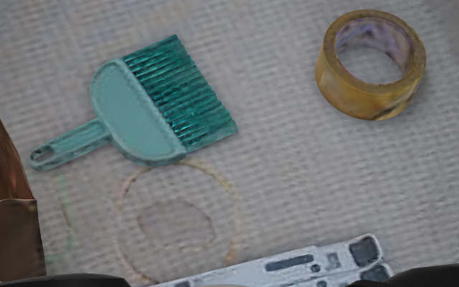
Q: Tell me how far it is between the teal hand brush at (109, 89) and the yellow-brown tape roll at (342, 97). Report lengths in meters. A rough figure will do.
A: 0.2
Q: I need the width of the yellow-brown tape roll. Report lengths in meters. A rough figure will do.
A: 0.1
